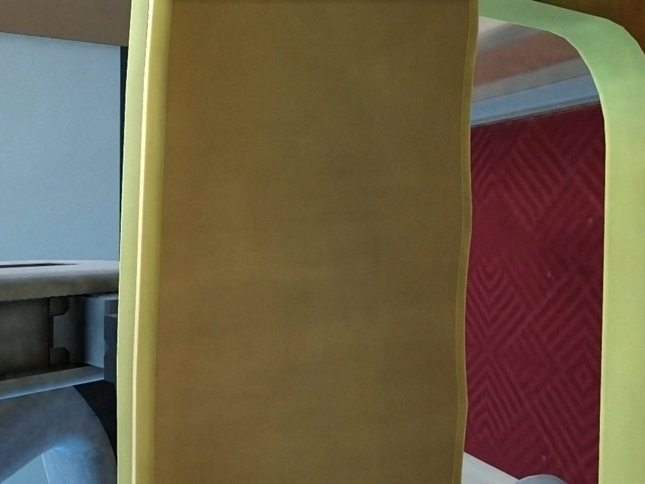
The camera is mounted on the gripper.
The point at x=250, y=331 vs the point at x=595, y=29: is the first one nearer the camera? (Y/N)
Y.
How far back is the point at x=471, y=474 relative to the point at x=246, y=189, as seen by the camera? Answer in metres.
1.19
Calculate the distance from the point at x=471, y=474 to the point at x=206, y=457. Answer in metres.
1.30
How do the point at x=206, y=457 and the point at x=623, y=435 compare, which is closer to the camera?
point at x=206, y=457
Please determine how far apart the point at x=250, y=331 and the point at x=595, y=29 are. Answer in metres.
0.09
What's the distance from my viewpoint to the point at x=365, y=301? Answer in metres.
0.07
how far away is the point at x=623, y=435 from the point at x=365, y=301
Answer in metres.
0.09
